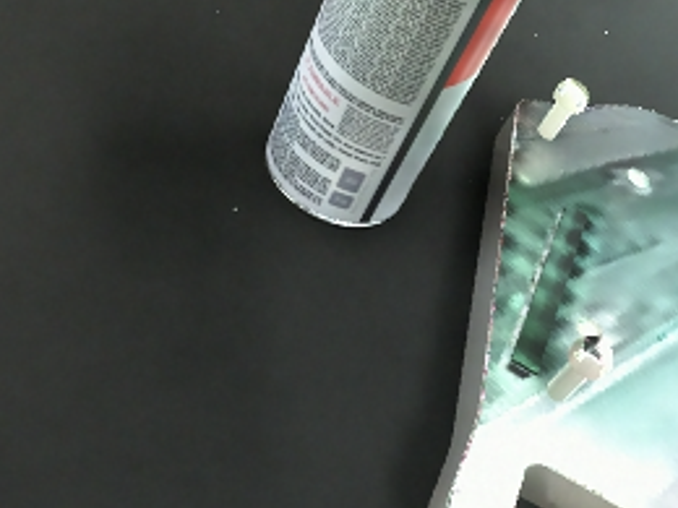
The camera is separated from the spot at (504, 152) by 36.2 cm.
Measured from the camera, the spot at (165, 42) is 35.0 cm away.
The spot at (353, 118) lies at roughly 28.4 cm from the camera.
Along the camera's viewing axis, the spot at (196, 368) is 26.3 cm out.
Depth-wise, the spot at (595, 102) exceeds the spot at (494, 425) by 18.3 cm.
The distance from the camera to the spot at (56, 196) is 28.7 cm.
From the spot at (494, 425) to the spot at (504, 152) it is 14.1 cm.
